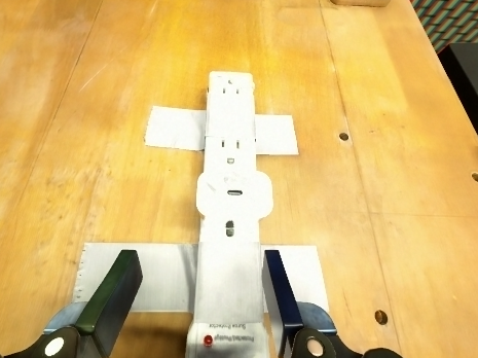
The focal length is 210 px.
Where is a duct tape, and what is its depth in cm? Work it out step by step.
Position in the image: (185, 124)
Endpoints: (150, 118), (293, 126)
Apparent span = √((293 - 150)² + (126 - 118)²) = 143 px
Physical span ≈ 14.9 cm
Distance from the camera = focal length · physical span / apparent span = 210 · 14.9 / 143 = 21.9 cm
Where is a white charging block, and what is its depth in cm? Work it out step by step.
Position in the image: (235, 209)
Endpoints: (196, 199), (272, 199)
Apparent span = 272 - 196 = 76 px
Physical span ≈ 4.1 cm
Distance from the camera = focal length · physical span / apparent span = 210 · 4.1 / 76 = 11.3 cm
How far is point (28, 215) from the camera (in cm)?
17.1
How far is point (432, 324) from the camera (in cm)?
15.5
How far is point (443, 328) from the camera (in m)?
0.154
